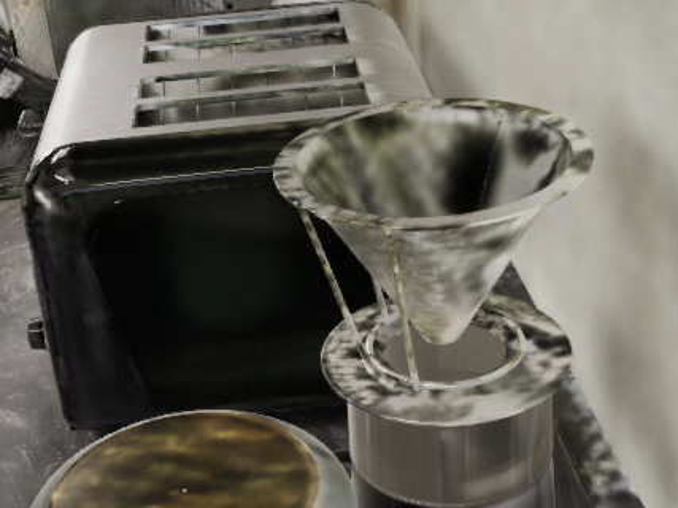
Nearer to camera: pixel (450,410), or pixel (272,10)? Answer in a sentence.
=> Checking pixel (450,410) against pixel (272,10), the one with less depth is pixel (450,410).
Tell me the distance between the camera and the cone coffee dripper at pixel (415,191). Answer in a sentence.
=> The cone coffee dripper at pixel (415,191) lies at roughly 47.6 centimeters from the camera.
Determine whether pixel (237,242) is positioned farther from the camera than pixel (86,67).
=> No
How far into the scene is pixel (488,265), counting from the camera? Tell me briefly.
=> Measured from the camera, pixel (488,265) is 42.3 centimeters away.
